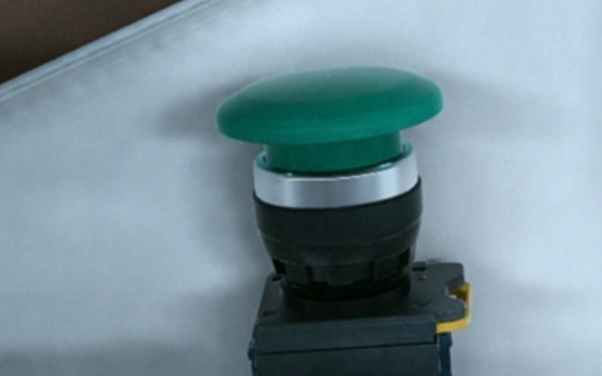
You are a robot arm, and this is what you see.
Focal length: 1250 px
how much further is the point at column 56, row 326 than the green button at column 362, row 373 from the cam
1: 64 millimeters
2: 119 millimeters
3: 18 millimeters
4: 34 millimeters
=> 4
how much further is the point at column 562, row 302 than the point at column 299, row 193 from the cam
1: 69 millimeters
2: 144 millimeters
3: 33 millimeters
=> 3
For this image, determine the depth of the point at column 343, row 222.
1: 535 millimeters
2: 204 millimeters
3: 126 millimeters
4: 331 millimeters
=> 2
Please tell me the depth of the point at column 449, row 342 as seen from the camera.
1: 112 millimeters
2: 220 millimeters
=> 2
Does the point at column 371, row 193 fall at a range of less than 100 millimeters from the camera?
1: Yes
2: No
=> 2
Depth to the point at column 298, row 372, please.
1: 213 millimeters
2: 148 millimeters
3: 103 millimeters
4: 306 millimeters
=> 1
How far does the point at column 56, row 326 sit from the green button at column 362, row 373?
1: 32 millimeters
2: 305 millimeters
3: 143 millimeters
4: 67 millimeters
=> 4
